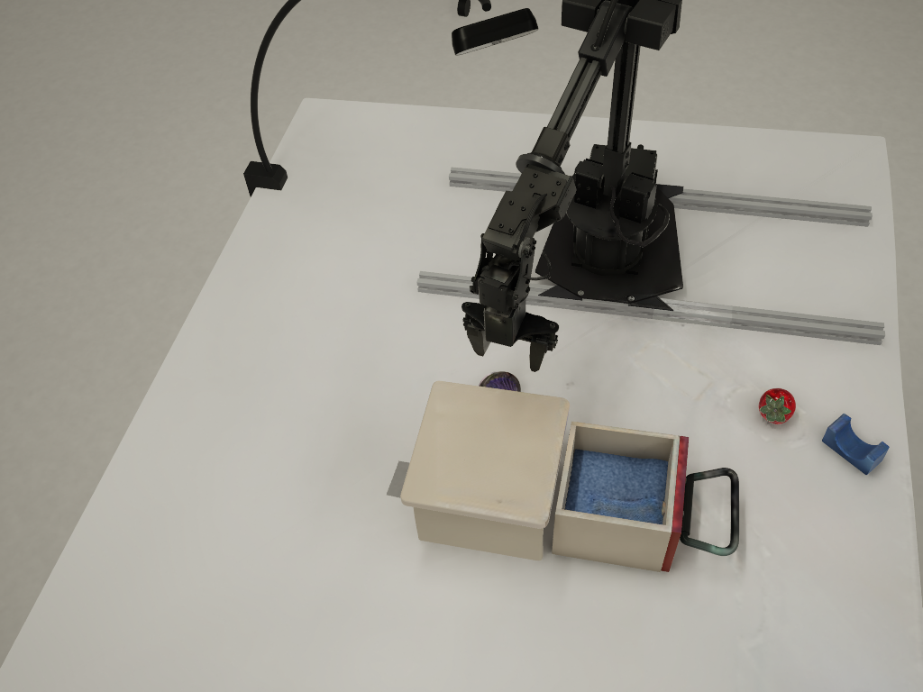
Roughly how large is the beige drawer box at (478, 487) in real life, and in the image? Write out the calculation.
Actual size ≈ 17.2 cm
Edges: (467, 548), (497, 388)
Apparent size = sqrt((497 - 467)^2 + (548 - 388)^2) = 163 px
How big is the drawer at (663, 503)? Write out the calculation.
Actual size ≈ 18.6 cm
Edges: (559, 489), (738, 513)
Apparent size = sqrt((738 - 559)^2 + (513 - 489)^2) = 181 px
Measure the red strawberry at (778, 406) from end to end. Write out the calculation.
Actual size ≈ 4.1 cm
Edges: (764, 392), (790, 418)
Apparent size = sqrt((790 - 764)^2 + (418 - 392)^2) = 37 px
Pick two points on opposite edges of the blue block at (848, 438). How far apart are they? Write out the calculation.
Actual size ≈ 6.7 cm
Edges: (830, 424), (880, 463)
Apparent size = sqrt((880 - 830)^2 + (463 - 424)^2) = 63 px
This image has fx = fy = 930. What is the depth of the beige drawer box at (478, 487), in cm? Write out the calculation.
Depth = focal length * actual size / apparent size = 930 * 17.2 / 163 = 98.1 cm
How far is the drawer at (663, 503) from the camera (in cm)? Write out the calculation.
Depth = focal length * actual size / apparent size = 930 * 18.6 / 181 = 95.6 cm
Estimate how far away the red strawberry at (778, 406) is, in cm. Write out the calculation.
Depth = focal length * actual size / apparent size = 930 * 4.1 / 37 = 103.1 cm
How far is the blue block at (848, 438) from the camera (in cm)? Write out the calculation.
Depth = focal length * actual size / apparent size = 930 * 6.7 / 63 = 98.9 cm
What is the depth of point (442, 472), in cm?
93.2
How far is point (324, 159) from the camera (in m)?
1.403
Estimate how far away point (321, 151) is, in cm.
141.5
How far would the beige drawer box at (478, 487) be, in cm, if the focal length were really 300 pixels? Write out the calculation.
Depth = focal length * actual size / apparent size = 300 * 17.2 / 163 = 31.7 cm
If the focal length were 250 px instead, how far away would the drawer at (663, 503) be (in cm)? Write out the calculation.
Depth = focal length * actual size / apparent size = 250 * 18.6 / 181 = 25.7 cm
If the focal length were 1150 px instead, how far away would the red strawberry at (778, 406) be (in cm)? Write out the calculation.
Depth = focal length * actual size / apparent size = 1150 * 4.1 / 37 = 127.4 cm
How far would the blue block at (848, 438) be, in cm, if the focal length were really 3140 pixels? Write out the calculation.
Depth = focal length * actual size / apparent size = 3140 * 6.7 / 63 = 333.9 cm
